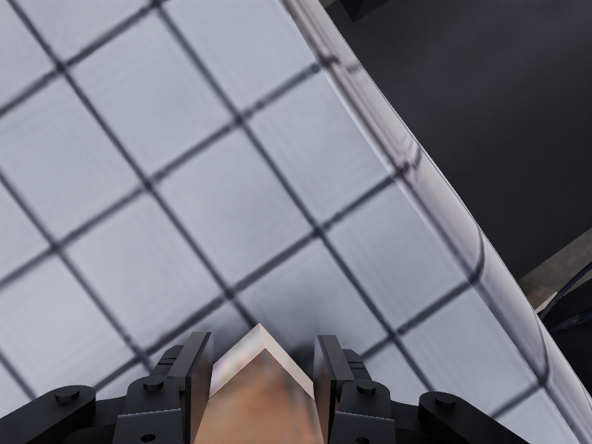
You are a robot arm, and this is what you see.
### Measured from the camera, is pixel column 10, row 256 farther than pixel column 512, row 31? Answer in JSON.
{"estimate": false}

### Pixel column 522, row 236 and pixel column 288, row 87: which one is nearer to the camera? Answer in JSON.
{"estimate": "pixel column 288, row 87"}

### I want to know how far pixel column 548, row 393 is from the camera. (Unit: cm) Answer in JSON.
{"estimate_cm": 16.8}

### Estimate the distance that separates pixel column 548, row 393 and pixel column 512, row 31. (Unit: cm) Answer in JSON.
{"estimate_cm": 72.5}

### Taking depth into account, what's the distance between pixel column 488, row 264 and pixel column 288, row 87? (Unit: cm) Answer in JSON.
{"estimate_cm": 10.7}

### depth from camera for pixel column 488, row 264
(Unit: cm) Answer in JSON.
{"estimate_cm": 17.9}

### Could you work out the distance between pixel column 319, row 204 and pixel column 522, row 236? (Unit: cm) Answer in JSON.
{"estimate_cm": 70.0}

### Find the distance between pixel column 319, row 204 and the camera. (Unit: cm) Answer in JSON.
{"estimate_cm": 15.8}

